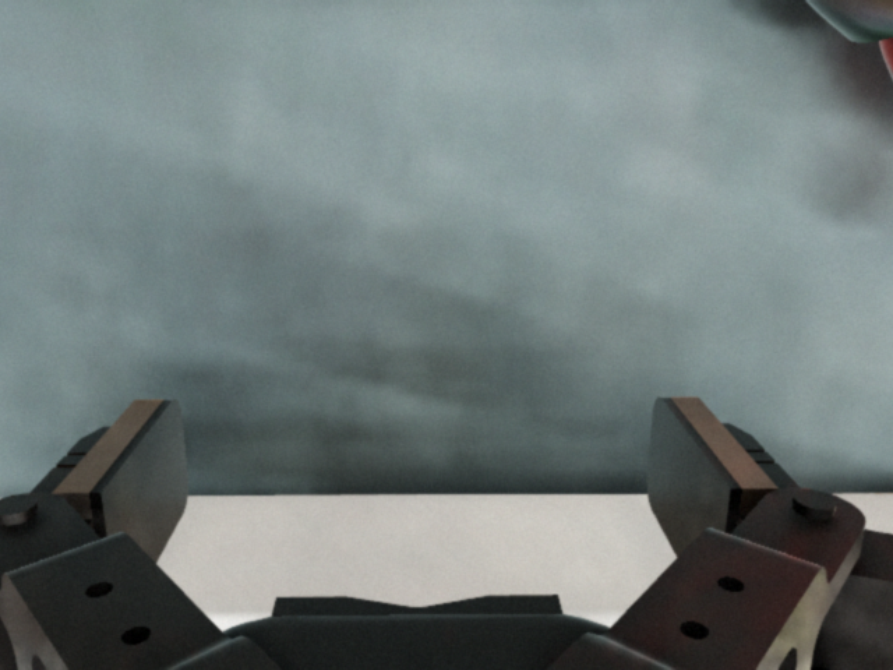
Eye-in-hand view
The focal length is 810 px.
Estimate how far the point at <563, 505> sits to the left or right of the gripper tips. -> right: 3.0 cm
How much left-right adjustment before the fingers are lined up with the point at <549, 511>? -> right: 2.7 cm
How far is the point at <582, 499> from the end effector fingertips? -> about 4.1 cm
How far is the point at <549, 511> from where the picture was taken? -> about 16.6 cm
What's the along-axis gap between the gripper tips and the point at <563, 505>? -> about 0.7 cm
